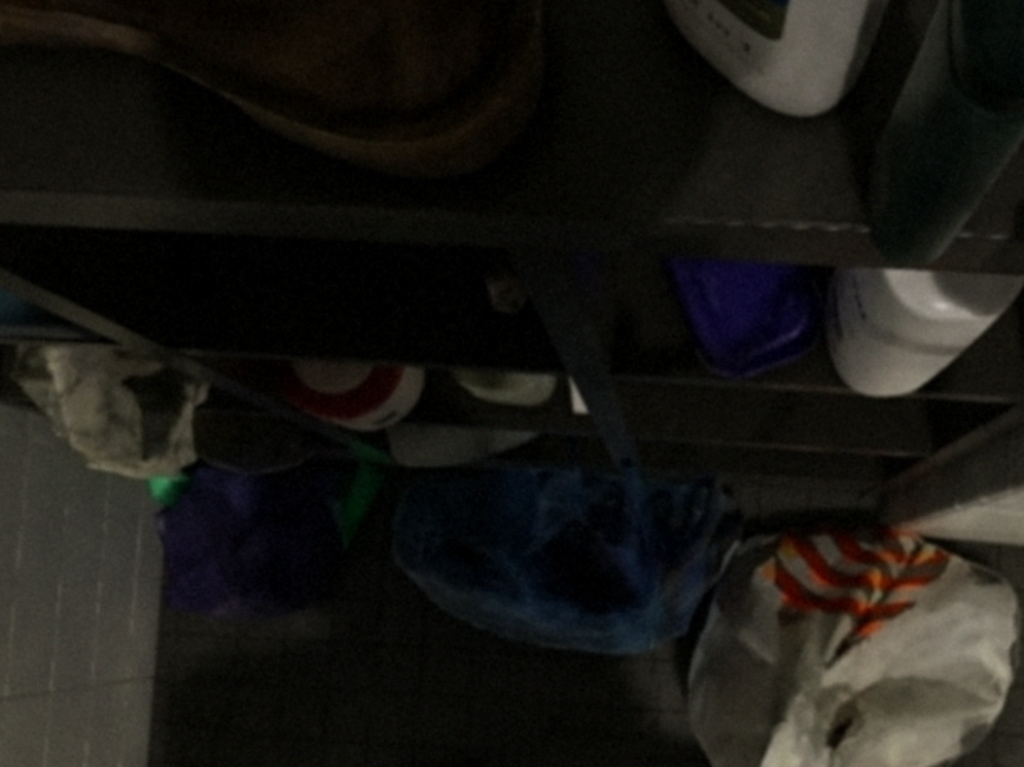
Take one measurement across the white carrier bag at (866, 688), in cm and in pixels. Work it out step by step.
Real size ≈ 29.8 cm
Opposite edges: (702, 633), (988, 730)
Apparent size = √((988 - 702)² + (730 - 633)²) = 302 px
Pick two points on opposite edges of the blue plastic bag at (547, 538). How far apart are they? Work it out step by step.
Real size ≈ 31.7 cm
Opposite edges: (400, 497), (711, 585)
Apparent size = √((711 - 400)² + (585 - 497)²) = 323 px
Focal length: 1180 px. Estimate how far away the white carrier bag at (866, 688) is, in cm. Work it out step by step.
Distance = focal length × real size / apparent size = 1180 × 29.8 / 302 = 116.4 cm
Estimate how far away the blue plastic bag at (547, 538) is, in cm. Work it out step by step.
Distance = focal length × real size / apparent size = 1180 × 31.7 / 323 = 115.8 cm
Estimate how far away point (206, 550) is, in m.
1.23
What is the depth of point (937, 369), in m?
0.58
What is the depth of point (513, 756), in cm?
127.4
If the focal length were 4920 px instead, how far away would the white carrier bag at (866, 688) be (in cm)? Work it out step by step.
Distance = focal length × real size / apparent size = 4920 × 29.8 / 302 = 485.5 cm
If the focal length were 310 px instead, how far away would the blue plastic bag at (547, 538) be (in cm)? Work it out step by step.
Distance = focal length × real size / apparent size = 310 × 31.7 / 323 = 30.4 cm
